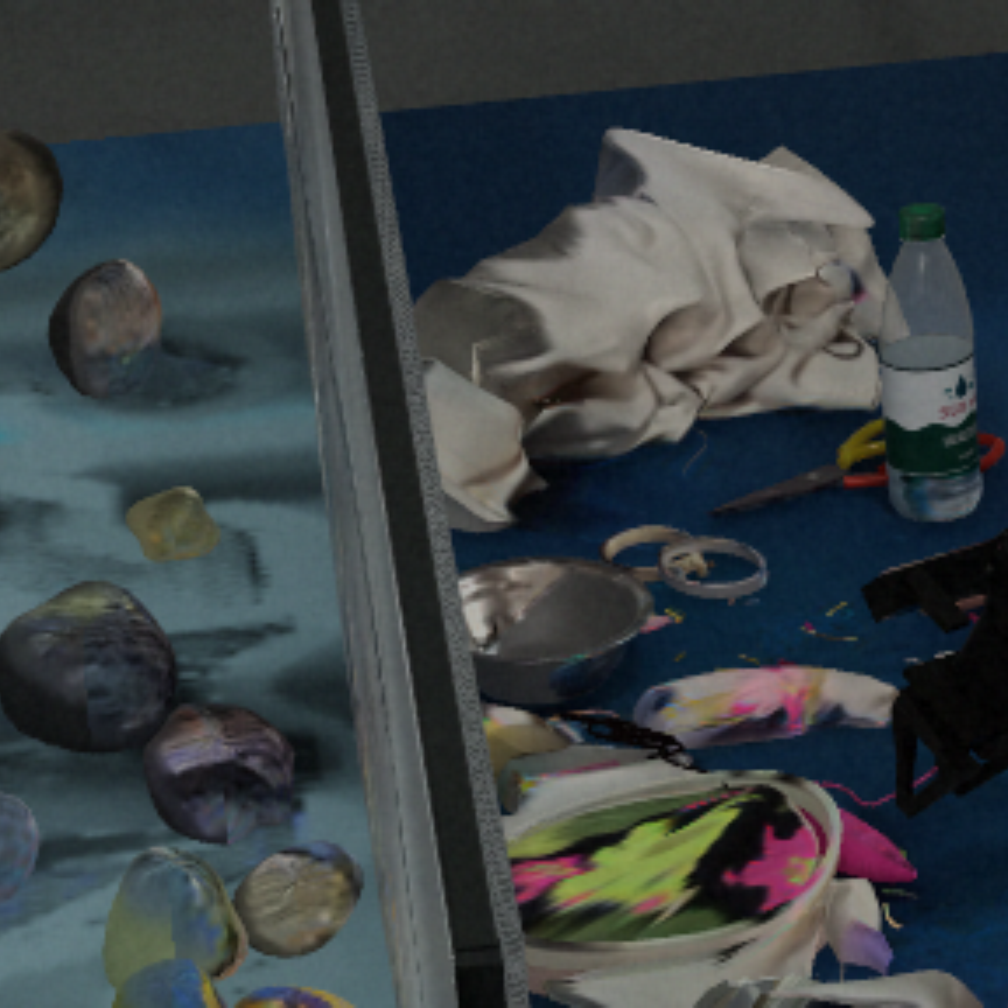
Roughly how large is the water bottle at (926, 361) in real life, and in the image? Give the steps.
Physical size ≈ 20.5 cm
Edges: (918, 242), (937, 520)
Size in the image = √((937 − 918)² + (520 − 242)²) = 279 px
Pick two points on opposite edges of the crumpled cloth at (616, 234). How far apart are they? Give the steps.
Physical size ≈ 31.3 cm
Edges: (420, 297), (818, 170)
Size in the image = √((818 − 420)² + (297 − 170)²) = 418 px
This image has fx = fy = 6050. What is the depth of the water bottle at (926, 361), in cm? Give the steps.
Depth = focal length × physical size ÷ size in the image = 6050 × 20.5 ÷ 279 = 444.5 cm
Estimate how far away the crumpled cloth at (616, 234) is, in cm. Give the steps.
Depth = focal length × physical size ÷ size in the image = 6050 × 31.3 ÷ 418 = 453.0 cm
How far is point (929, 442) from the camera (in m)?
4.30
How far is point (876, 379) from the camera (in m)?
4.52
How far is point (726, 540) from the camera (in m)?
4.30
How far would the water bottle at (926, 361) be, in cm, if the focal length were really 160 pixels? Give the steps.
Depth = focal length × physical size ÷ size in the image = 160 × 20.5 ÷ 279 = 11.8 cm
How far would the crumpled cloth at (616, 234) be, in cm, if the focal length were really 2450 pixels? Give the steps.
Depth = focal length × physical size ÷ size in the image = 2450 × 31.3 ÷ 418 = 183.5 cm
